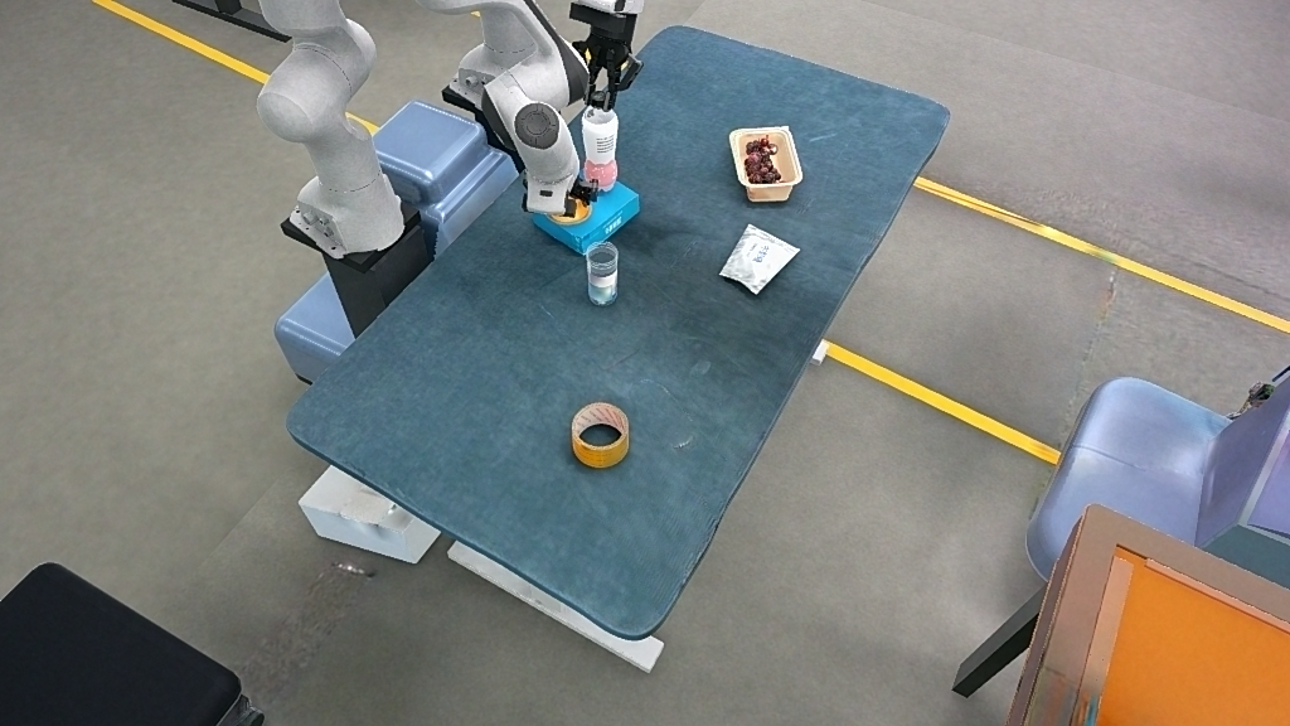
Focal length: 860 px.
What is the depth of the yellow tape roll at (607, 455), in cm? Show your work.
Actual span: about 10.5 cm
Edge pixels: (600, 402), (600, 467)
Span in pixels = 467 - 402 = 65 px
Depth = focal length * actual span / span in pixels = 860 * 10.5 / 65 = 138.9 cm
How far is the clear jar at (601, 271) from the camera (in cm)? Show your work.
Actual span: about 11.7 cm
Edge pixels: (601, 242), (601, 304)
Span in pixels = 304 - 242 = 62 px
Depth = focal length * actual span / span in pixels = 860 * 11.7 / 62 = 162.3 cm
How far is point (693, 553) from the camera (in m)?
1.295
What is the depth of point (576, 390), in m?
1.471
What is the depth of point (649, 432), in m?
1.422
